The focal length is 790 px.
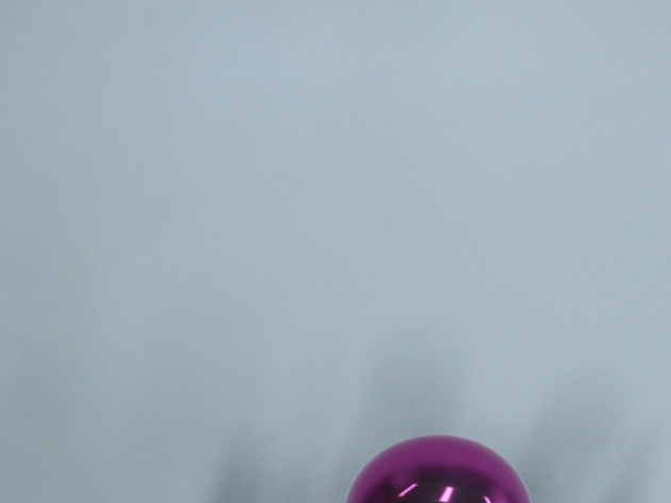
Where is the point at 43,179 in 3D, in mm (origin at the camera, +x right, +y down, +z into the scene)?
(-49, -12, 145)

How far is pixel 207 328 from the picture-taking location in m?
0.155

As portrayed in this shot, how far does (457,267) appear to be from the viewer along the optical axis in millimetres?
145

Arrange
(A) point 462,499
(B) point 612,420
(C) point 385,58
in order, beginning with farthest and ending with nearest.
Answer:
(B) point 612,420 → (C) point 385,58 → (A) point 462,499

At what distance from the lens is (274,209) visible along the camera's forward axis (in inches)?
5.65

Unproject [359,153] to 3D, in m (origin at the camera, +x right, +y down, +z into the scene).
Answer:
(0.004, -0.017, 0.138)

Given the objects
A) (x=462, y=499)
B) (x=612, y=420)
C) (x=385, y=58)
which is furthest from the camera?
(x=612, y=420)

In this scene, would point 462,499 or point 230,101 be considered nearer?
point 462,499

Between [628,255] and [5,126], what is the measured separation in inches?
4.33

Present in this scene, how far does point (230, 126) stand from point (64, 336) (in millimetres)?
53

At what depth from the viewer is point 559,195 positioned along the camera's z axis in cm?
13.7

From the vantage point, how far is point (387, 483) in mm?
77

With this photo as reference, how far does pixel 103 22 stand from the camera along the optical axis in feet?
0.436

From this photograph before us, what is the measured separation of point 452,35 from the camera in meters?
0.128

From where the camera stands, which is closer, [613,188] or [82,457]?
[613,188]

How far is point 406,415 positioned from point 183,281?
0.165 feet

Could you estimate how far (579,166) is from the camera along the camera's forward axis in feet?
0.442

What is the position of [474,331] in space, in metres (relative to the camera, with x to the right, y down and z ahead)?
(0.027, 0.015, 0.150)

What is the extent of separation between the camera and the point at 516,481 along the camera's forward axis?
0.256 feet

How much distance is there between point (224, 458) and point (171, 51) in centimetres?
8.1

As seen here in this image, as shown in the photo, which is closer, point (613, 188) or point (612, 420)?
point (613, 188)

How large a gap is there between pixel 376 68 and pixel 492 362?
6.1cm
